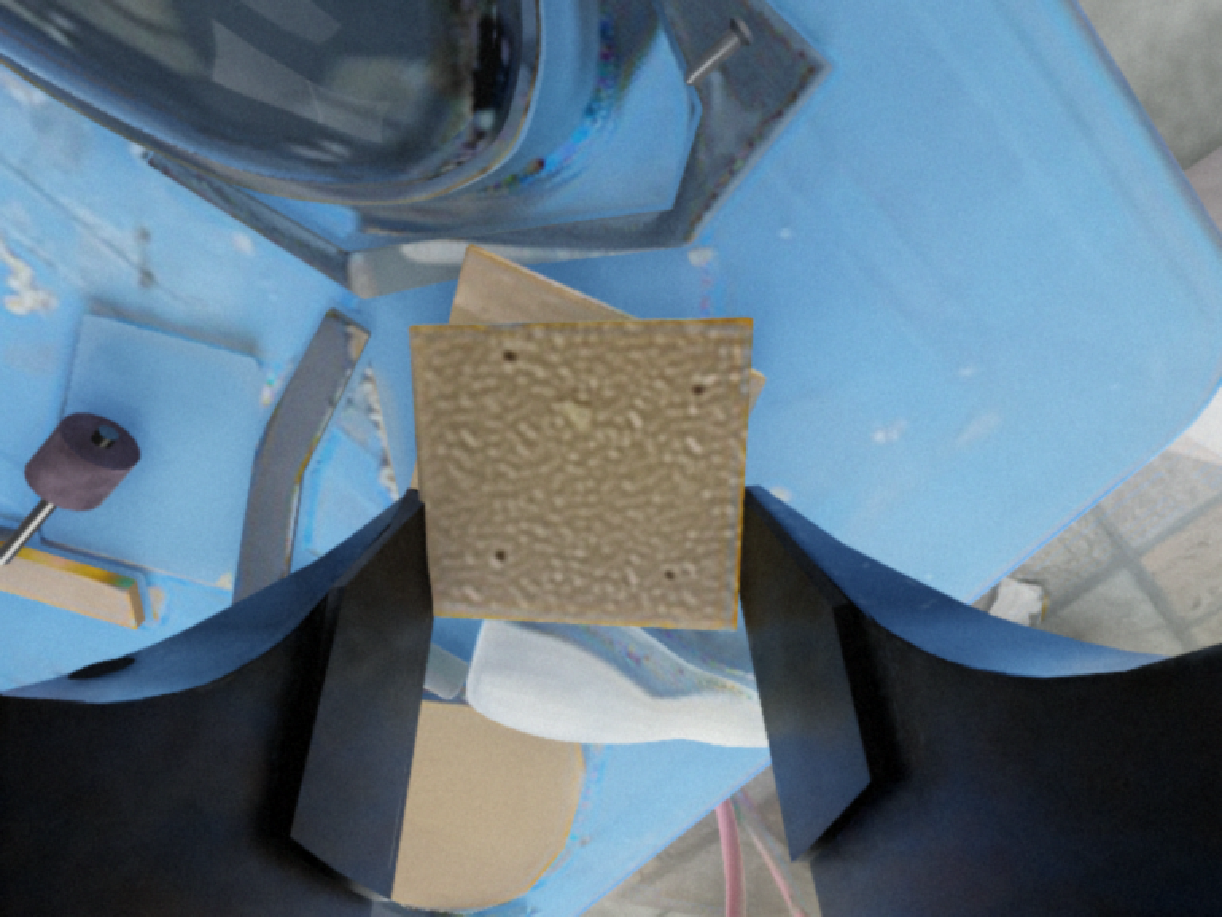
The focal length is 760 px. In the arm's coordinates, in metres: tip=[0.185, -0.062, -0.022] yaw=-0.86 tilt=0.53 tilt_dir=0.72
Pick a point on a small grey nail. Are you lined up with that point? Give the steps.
Small grey nail: at (729, 42)
Spot straight below the gripper: (582, 453)
Error right in the image ~ 0.026 m
Error up in the image ~ 0.075 m
Image right, in the arm's axes = (cos(yaw), sin(yaw)) = (cos(-0.86), sin(-0.86)) = (0.652, -0.758)
Image up, in the arm's axes = (-sin(yaw), cos(yaw)) = (0.758, 0.652)
Move = error right * image right + error up * image up = 0.026 * (0.652, -0.758) + 0.075 * (0.758, 0.652) = (0.074, 0.029) m
Target = tip + move = (0.185, -0.062) + (0.074, 0.029) = (0.259, -0.033) m
Distance to move = sqrt(0.074**2 + 0.029**2) = 0.079 m
Lined up (within 0.02 m)? 0.079 >= 0.02, so no
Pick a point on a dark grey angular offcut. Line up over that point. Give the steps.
Dark grey angular offcut: at (759, 110)
Spot straight below the gripper: (582, 453)
Error right in the image ~ 0.033 m
Error up in the image ~ 0.064 m
Image right, in the arm's axes = (cos(yaw), sin(yaw)) = (cos(-0.86), sin(-0.86)) = (0.652, -0.758)
Image up, in the arm's axes = (-sin(yaw), cos(yaw)) = (0.758, 0.652)
Move = error right * image right + error up * image up = 0.033 * (0.652, -0.758) + 0.064 * (0.758, 0.652) = (0.070, 0.017) m
Target = tip + move = (0.185, -0.062) + (0.070, 0.017) = (0.255, -0.045) m
Distance to move = sqrt(0.070**2 + 0.017**2) = 0.072 m
Lined up already (within 0.02 m)? 0.072 >= 0.02, so no
